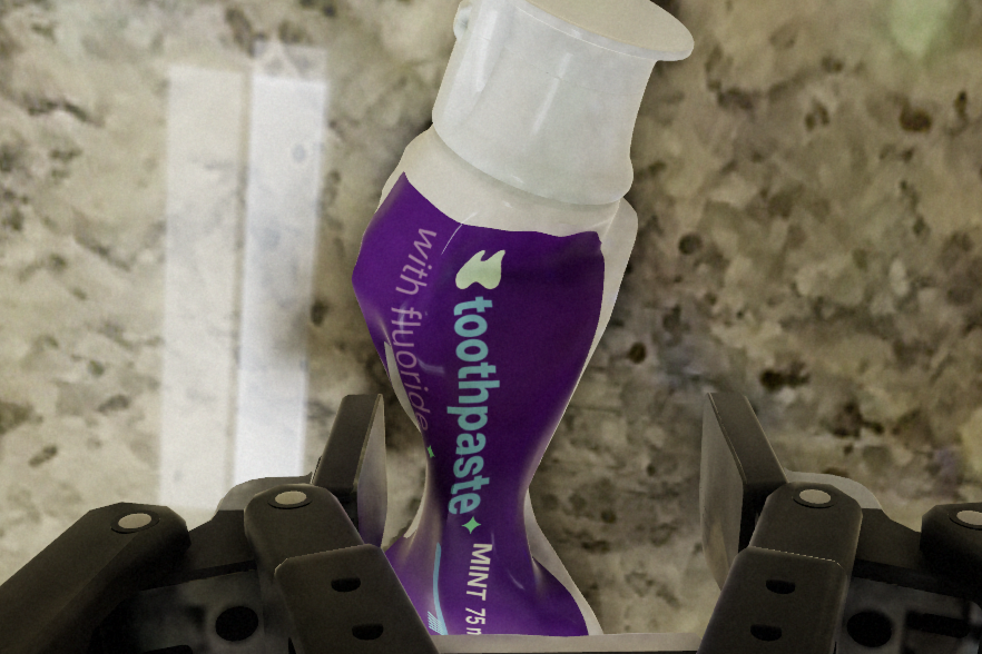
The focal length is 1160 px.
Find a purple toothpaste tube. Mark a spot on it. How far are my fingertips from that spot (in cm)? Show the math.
Where the fingertips would meet: pixel (542, 442), depth ≈ 19.7 cm
Purple toothpaste tube: pixel (463, 233), depth ≈ 16.3 cm
Forward = object depth - fingertip depth = 16.3 - 19.7 = -3.4 cm
Right of the fingertips ≈ -1.2 cm
Down from the fingertips ≈ -3.1 cm
Total distance = √(forward² + right² + down²) = √((-3.4)² + (-1.2)² + (-3.1)²) = 4.8 cm
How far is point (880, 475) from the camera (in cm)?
20.8
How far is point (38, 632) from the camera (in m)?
0.12
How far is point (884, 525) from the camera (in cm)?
15.2
